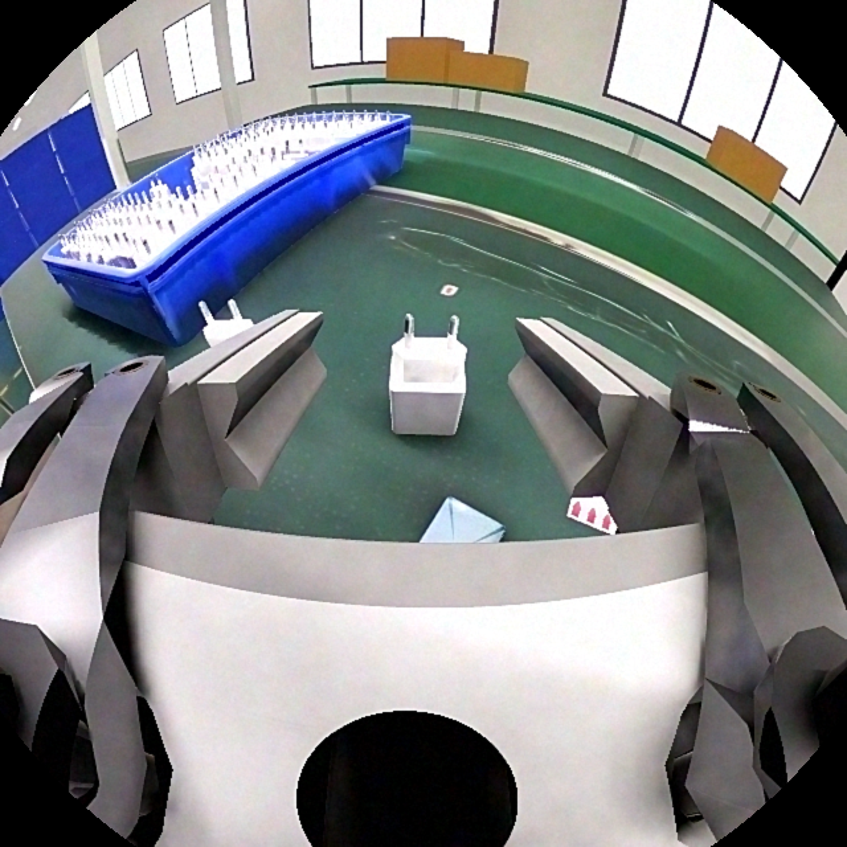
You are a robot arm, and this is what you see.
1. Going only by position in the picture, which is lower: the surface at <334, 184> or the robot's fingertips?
The robot's fingertips
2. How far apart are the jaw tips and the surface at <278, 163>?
Around 0.326 m
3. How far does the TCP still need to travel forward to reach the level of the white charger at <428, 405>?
Around 0.056 m
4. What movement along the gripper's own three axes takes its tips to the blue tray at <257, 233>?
Left by 0.144 m; up by 0.054 m; forward by 0.202 m
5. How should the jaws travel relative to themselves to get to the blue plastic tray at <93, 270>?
Left by 0.263 m; up by 0.054 m; forward by 0.109 m
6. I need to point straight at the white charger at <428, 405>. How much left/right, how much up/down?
Right by 0.004 m; down by 0.048 m
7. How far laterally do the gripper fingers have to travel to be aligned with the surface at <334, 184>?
Left by 0.095 m
